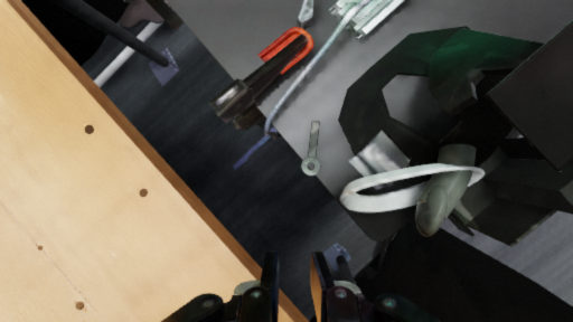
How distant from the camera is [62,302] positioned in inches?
10.88

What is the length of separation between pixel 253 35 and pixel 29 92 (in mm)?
225

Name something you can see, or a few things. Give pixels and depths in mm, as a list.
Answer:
- spanner (309, 172): 271 mm

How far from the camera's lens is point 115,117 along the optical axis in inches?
10.77

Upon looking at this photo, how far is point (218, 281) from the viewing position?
0.871 feet

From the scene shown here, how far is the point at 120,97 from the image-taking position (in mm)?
1154

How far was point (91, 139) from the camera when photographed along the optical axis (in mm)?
269

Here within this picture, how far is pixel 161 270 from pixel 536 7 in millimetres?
429

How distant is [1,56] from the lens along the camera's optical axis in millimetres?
271

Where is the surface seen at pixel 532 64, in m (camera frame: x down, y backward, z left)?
(-0.054, -0.156, -0.138)

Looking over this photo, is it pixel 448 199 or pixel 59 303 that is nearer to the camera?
pixel 448 199

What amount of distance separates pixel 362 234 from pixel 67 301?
99.5 centimetres

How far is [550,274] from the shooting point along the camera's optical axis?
1.072 meters

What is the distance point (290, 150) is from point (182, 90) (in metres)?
0.504

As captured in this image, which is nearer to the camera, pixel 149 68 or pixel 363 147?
pixel 363 147

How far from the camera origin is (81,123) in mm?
269

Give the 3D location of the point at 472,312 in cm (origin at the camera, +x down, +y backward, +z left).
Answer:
(31.8, -58.3, -39.0)

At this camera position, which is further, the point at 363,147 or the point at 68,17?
the point at 68,17
